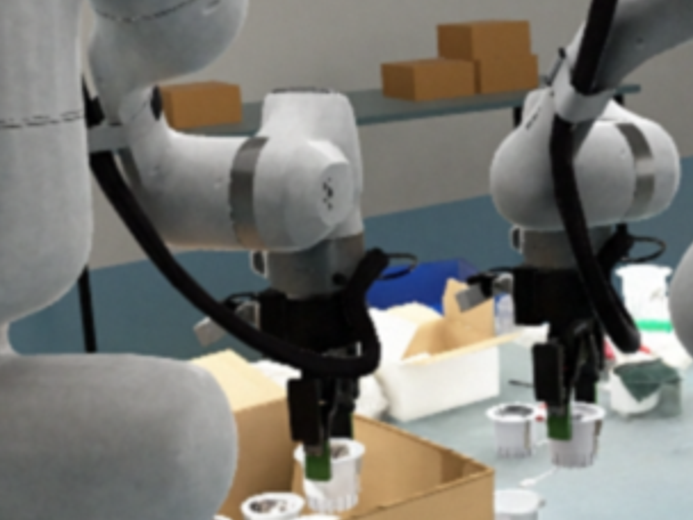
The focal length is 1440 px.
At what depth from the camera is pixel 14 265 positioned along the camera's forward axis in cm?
78.6

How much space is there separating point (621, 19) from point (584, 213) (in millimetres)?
191

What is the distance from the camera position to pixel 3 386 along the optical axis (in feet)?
2.680

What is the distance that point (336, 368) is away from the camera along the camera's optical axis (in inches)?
47.97

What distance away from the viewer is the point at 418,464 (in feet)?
4.719

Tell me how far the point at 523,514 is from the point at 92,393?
73.8cm

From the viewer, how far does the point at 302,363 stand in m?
1.207

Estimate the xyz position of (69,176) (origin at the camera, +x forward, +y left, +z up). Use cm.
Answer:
(80.2, 15.3, 4.6)

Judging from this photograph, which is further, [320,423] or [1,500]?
[320,423]

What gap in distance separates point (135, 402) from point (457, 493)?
1.906ft

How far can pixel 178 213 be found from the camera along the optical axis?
1194mm

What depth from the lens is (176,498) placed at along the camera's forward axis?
794mm

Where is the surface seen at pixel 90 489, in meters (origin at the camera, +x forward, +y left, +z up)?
(0.792, 0.140, -0.125)

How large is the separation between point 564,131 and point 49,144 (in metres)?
0.537

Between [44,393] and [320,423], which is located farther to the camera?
[320,423]

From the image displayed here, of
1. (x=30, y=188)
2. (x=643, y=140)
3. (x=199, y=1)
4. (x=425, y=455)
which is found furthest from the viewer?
(x=425, y=455)

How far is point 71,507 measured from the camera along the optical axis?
79.7 cm

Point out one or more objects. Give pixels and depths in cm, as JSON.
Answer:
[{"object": "cup", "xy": [650, 400], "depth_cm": 183.9}, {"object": "white led fixture", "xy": [580, 450], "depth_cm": 144.7}]
